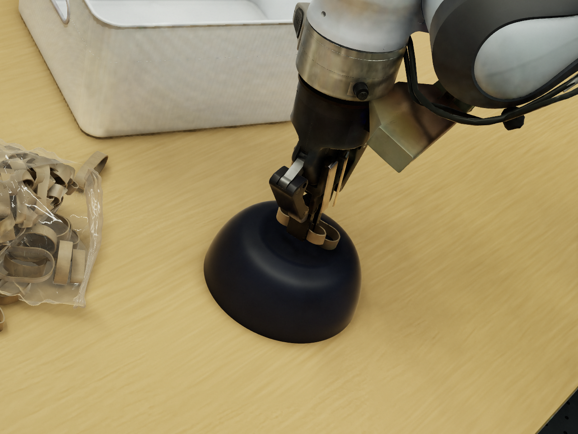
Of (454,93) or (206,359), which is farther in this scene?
(206,359)

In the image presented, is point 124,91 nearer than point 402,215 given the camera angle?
Yes

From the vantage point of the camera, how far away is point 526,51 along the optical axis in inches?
25.68

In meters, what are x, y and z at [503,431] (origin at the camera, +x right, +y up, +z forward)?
(0.214, -0.214, 0.927)

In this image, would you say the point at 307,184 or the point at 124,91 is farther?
the point at 124,91

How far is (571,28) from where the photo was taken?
25.76 inches

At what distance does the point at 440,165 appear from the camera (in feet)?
4.06

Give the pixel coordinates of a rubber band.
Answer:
(314, 236)

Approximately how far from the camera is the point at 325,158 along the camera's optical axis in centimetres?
83.8

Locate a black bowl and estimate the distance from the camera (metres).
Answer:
(256, 265), 0.908 metres

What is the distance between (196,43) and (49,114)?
0.636 ft

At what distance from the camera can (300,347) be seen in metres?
0.93

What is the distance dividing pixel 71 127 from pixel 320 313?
375mm

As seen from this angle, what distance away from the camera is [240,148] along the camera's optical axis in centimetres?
113.4

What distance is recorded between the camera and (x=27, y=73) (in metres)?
1.12

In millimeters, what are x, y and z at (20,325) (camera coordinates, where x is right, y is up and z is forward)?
(-244, -99, 845)

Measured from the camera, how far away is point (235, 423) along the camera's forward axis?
2.748ft

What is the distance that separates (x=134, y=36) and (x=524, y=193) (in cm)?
57.2

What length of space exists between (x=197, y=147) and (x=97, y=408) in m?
0.40
